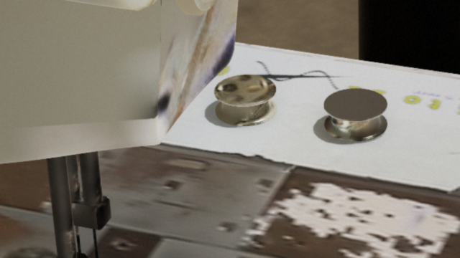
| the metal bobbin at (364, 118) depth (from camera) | 27.1 inches |
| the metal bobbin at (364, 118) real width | 0.8 inches |
